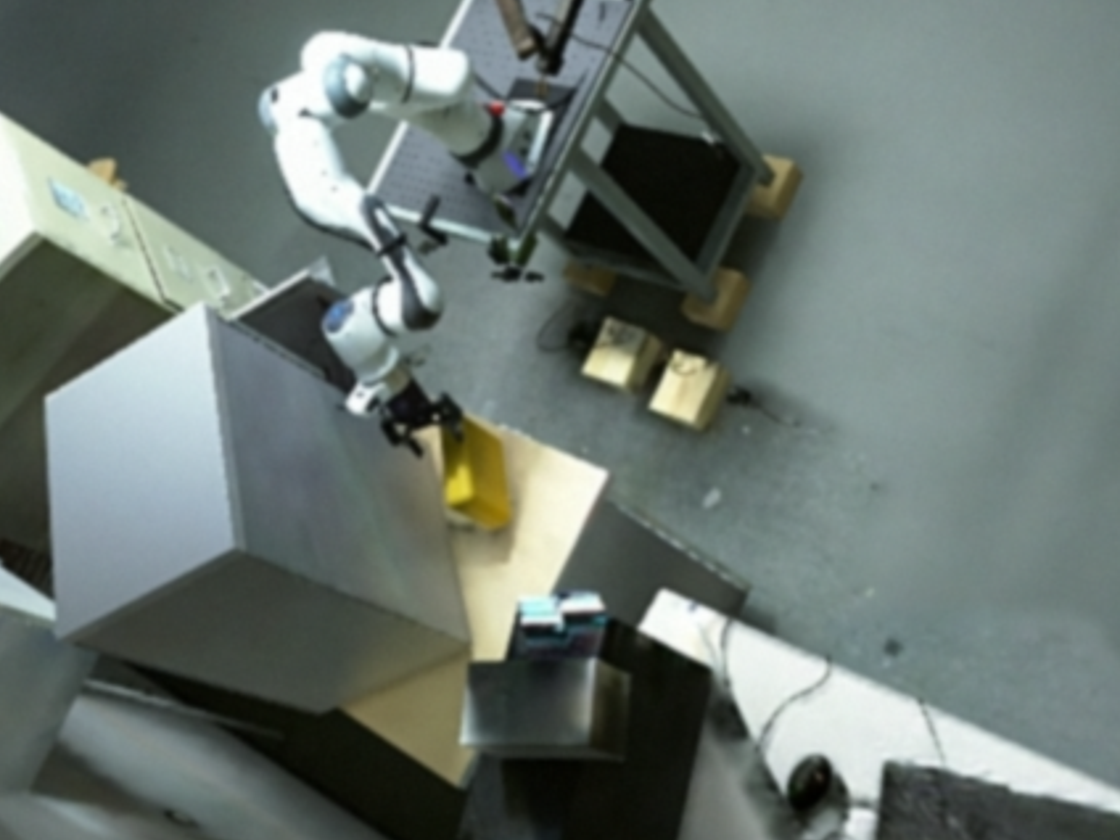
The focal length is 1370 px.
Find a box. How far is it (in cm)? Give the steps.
Position in the image: (585, 706)
Edge pixels: (464, 706), (628, 709)
Span in the image = sqrt((628 - 464)^2 + (709 - 706)^2) = 164 px
Real span: about 25.0 cm
Distance = focal length * real span / span in the image = 1370 * 25.0 / 164 = 208.8 cm
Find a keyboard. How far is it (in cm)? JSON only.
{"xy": [920, 830], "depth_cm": 219.2}
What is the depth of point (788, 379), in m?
3.44
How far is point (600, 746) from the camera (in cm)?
201.6
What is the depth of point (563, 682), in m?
2.05
